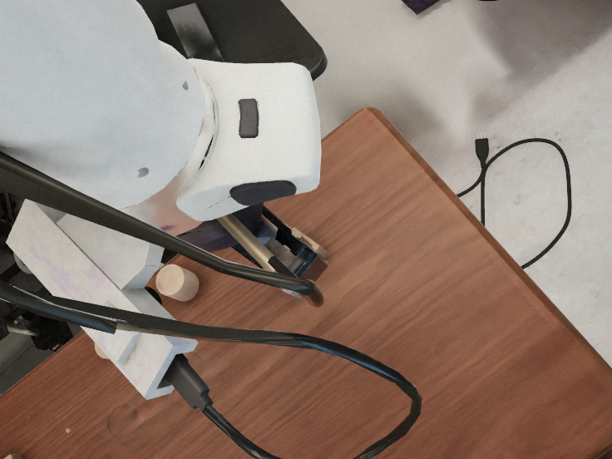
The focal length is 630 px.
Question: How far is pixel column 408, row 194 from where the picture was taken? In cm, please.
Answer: 54.8 cm

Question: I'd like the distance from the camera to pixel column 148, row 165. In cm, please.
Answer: 26.9 cm

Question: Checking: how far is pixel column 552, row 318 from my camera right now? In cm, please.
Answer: 48.3 cm

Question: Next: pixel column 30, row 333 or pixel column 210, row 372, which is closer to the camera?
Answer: pixel column 210, row 372

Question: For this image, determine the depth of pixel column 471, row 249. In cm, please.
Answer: 51.8 cm

